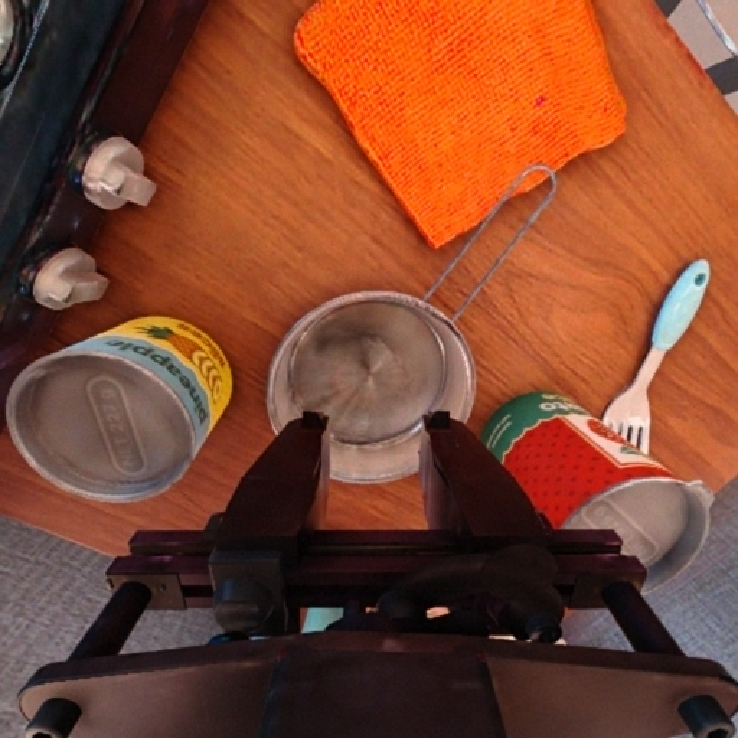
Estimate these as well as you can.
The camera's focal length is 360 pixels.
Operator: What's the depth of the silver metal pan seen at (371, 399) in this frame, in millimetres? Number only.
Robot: 201
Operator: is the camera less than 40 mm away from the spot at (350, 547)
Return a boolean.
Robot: False
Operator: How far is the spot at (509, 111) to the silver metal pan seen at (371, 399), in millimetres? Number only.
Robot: 147
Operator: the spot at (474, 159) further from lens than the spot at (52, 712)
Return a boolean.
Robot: True
